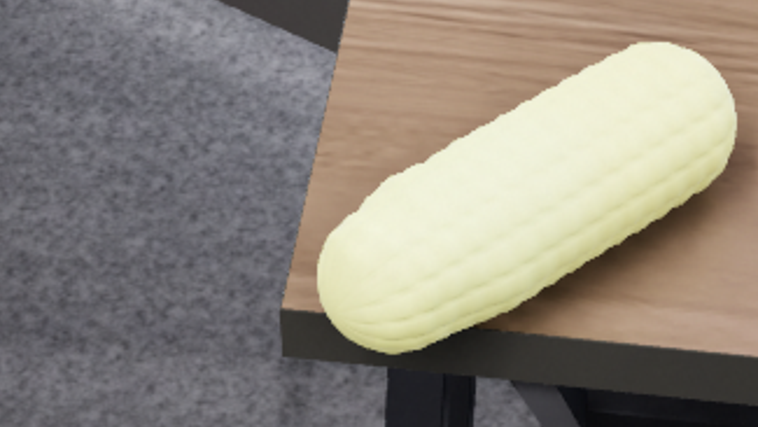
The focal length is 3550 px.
Operator: How wide do my fingers need to spread to hold the yellow toy corn?
a) 6 centimeters
b) 3 centimeters
Robot: b
Operator: Actual length of the yellow toy corn, please.
a) 31 centimeters
b) 56 centimeters
c) 17 centimeters
d) 9 centimeters
Robot: d
